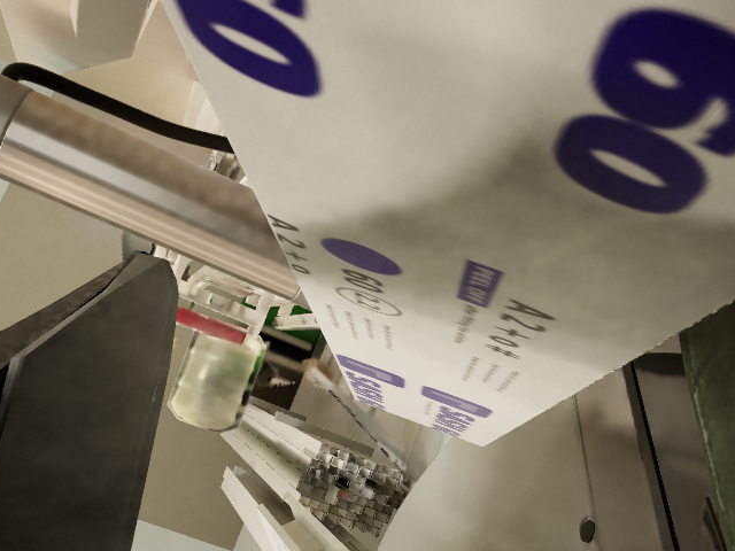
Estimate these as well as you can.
### How far does the black hose at (61, 83) lie from the point of view of this shot?
325 mm.

### Is pixel (443, 192) further away from the camera than pixel (69, 361)? (Y/N)
N.

### Pixel (479, 302) — depth?
123 mm.

### Compare pixel (702, 313) with pixel (407, 69): which one is closer to the camera?
Pixel (407, 69).

### please estimate depth for pixel (517, 242)
92 mm.

### Depth of pixel (431, 206) from the viewer?
91 mm.

